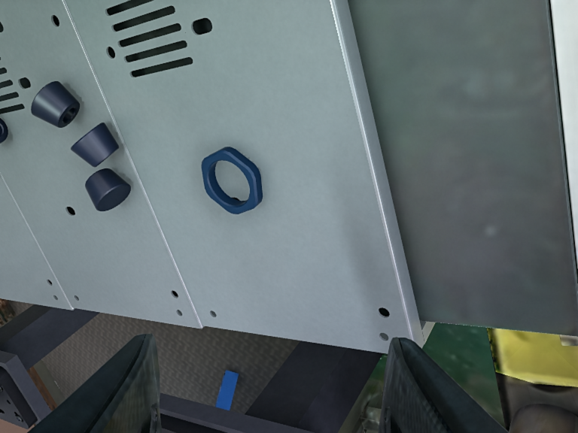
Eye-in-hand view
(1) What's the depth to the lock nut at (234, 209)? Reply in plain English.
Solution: 212 mm.
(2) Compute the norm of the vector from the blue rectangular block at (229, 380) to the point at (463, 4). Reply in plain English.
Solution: I get 1677 mm.
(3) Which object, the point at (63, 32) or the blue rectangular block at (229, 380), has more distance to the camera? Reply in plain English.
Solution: The blue rectangular block at (229, 380).
